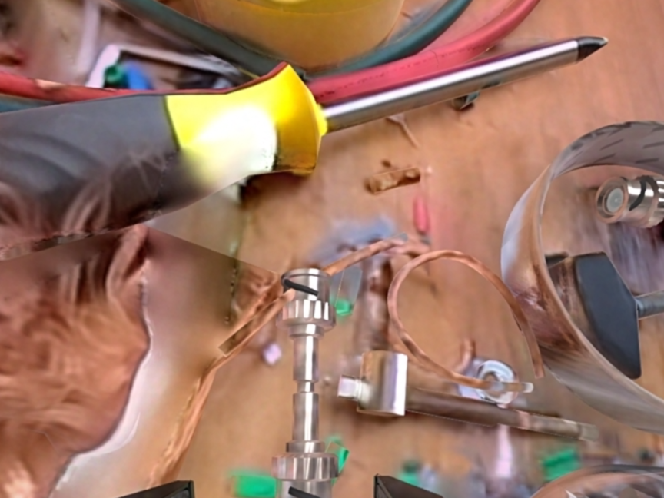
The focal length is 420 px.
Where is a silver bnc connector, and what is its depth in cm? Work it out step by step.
Pixel: (633, 198)
Edge pixels: (652, 175), (652, 225)
Size in the image = 225 − 175 = 50 px
True size ≈ 1.4 cm
Depth = focal length × true size ÷ size in the image = 420 × 1.4 ÷ 50 = 11.8 cm
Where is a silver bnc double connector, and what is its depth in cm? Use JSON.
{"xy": [305, 327], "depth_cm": 9.7}
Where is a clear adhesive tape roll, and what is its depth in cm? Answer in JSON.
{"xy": [655, 141], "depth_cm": 12.0}
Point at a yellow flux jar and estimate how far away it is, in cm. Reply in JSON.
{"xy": [366, 15], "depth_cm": 11.4}
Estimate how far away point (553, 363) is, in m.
0.104
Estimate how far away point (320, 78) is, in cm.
12.5
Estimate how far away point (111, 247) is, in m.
0.101
